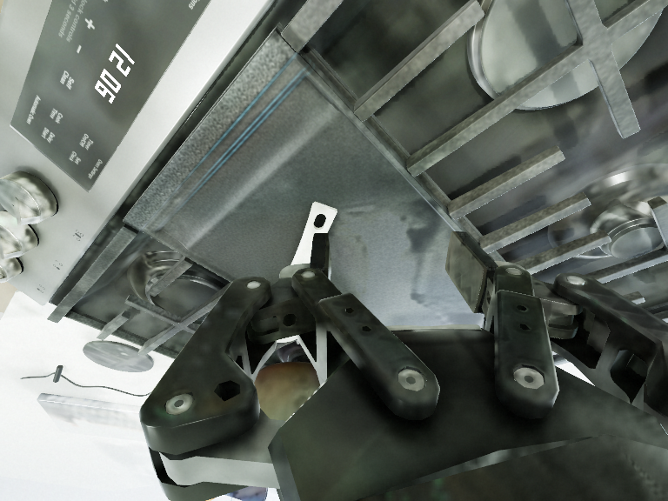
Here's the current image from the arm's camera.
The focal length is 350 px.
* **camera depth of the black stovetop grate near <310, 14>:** 7.6 inches.
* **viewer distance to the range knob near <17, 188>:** 12.5 inches.
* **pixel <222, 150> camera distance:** 10.5 inches.
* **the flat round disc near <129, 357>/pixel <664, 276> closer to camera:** Pixel <664, 276>.
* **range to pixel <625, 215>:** 12.7 inches.
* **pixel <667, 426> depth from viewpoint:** 3.1 inches.
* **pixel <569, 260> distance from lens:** 15.8 inches.
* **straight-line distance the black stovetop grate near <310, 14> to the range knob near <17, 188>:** 12.4 inches.
